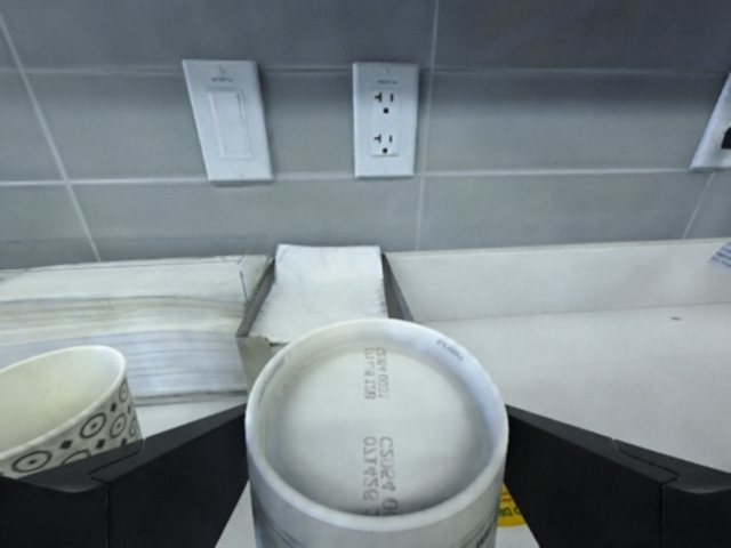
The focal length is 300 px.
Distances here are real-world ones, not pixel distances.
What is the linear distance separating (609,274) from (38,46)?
2.331 feet

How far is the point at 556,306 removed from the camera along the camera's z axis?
0.45 m

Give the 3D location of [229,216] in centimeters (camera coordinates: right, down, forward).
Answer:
(-16.5, -7.0, 36.0)

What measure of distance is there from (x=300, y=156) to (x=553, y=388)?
377 mm

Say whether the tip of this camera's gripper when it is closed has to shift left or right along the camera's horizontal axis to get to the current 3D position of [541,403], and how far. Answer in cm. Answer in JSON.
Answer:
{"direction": "right", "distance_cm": 17.7}

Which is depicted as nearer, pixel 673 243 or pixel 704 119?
pixel 704 119

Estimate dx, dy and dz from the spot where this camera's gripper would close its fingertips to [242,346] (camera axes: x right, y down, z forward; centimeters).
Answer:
(-9.5, 1.0, 13.5)

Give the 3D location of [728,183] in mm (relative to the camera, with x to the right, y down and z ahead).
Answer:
(495, -124, 407)

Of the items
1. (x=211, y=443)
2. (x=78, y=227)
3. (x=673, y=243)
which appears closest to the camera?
(x=211, y=443)

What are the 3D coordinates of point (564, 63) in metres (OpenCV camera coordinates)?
(0.219, -0.232, 0.328)

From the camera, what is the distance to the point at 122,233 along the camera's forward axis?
356mm

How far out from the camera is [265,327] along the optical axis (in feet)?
0.86

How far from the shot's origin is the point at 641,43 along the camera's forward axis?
0.33m

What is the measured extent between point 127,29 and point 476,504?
42.9cm

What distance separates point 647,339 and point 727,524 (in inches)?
19.43

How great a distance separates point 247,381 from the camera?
9.46 inches

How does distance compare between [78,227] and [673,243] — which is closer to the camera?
[78,227]

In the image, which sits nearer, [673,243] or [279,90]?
[279,90]

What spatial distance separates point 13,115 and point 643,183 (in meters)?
0.73

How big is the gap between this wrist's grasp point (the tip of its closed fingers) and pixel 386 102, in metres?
0.33

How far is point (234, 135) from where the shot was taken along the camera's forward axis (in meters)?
0.32

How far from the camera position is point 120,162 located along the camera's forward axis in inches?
12.80

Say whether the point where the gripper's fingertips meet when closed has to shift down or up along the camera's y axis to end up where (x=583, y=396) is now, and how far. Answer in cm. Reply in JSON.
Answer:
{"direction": "down", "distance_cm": 8.3}

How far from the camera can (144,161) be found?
32.7 cm

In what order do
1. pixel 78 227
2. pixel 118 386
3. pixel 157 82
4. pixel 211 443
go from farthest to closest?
pixel 78 227, pixel 157 82, pixel 118 386, pixel 211 443

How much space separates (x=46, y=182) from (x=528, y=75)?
542 millimetres

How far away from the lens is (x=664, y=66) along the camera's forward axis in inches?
13.34
